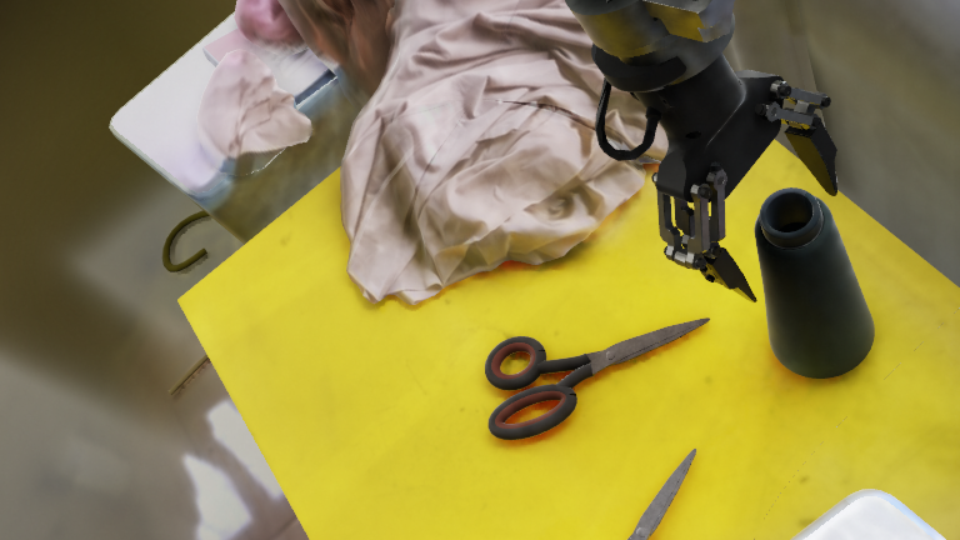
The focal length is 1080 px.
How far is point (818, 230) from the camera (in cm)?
64.5
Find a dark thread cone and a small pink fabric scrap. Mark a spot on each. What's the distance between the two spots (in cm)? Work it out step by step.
Dark thread cone: at (814, 259), depth ≈ 65.1 cm
Small pink fabric scrap: at (241, 116), depth ≈ 108.7 cm
Gap across the image ≈ 46.5 cm
Depth gap = 108.7 − 65.1 = 43.6 cm
Straight-line distance = √(gap across the image² + depth gap²) = √(46.5² + 43.6²) = 63.7 cm
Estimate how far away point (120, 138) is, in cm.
119.9
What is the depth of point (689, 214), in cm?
63.9
